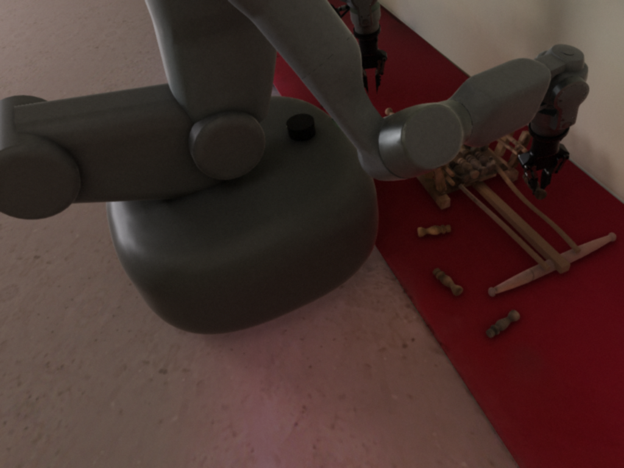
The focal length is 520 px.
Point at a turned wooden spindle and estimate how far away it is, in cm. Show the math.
Location: (442, 275)
Endpoints: (434, 269), (460, 293)
Size in the image = √((460 - 434)² + (293 - 269)²) = 35 px
Physical size ≈ 7.6 cm
Depth = focal length · physical size / size in the image = 520 · 7.6 / 35 = 112.9 cm
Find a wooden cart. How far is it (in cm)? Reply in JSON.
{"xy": [437, 191], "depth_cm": 126.6}
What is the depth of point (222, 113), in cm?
92.2
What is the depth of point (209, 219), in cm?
98.4
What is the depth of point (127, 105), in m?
0.907
